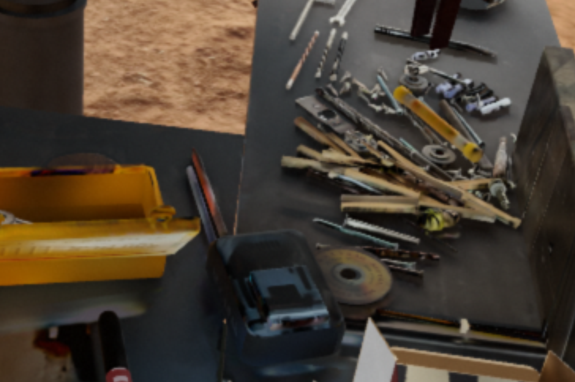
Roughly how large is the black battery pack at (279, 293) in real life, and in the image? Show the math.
Physical size ≈ 8.4 cm
Endpoints: (224, 315), (325, 277)
Apparent size = √((325 − 224)² + (315 − 277)²) = 108 px
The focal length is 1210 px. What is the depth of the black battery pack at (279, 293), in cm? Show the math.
Distance = focal length × physical size / apparent size = 1210 × 8.4 / 108 = 94.1 cm
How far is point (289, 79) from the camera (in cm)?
123.6
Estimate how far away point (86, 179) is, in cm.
102.2
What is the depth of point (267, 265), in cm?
94.4
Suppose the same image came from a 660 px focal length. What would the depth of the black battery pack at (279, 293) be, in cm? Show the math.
Distance = focal length × physical size / apparent size = 660 × 8.4 / 108 = 51.3 cm
